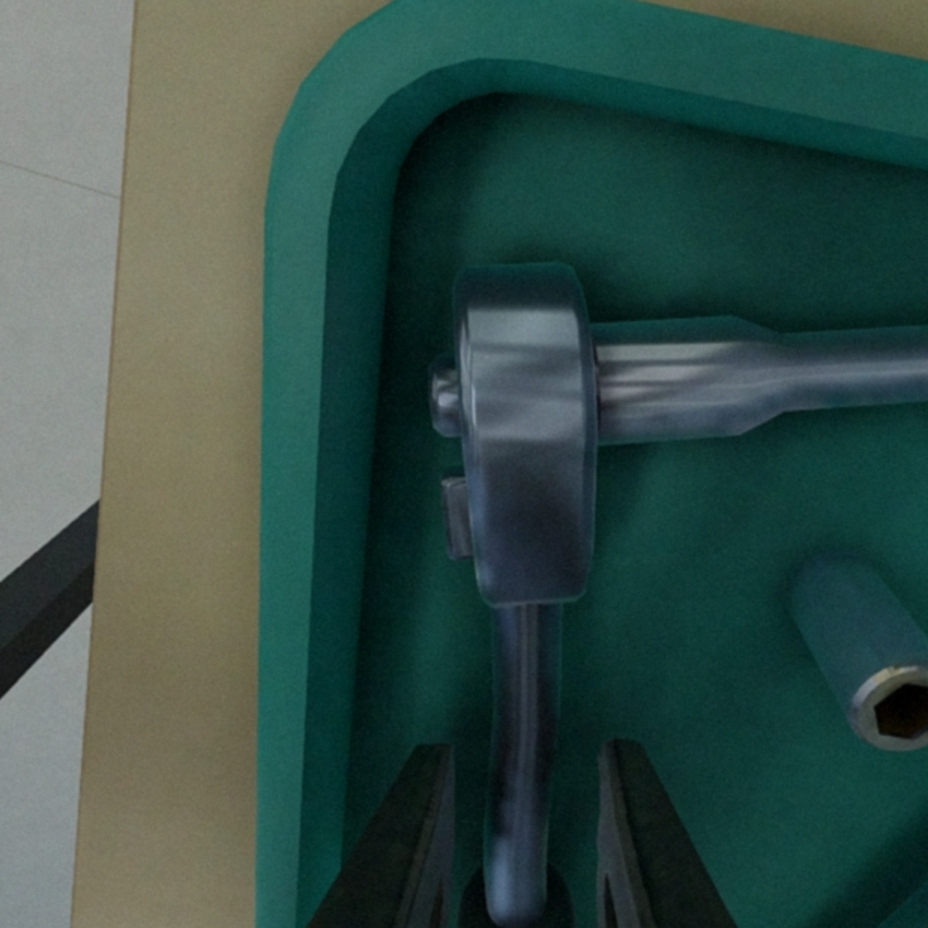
TCP delta to the spot at pixel (162, 662)	left 5.2 centimeters; up 0.9 centimeters; forward 1.2 centimeters
the spot at pixel (774, 289) left-right offset from the jaws	right 2.8 centimeters
the spot at pixel (774, 289) vert. offset from the gripper axis, wrist cam	up 6.2 centimeters
distance camera to the spot at pixel (774, 289)	8.0 centimeters
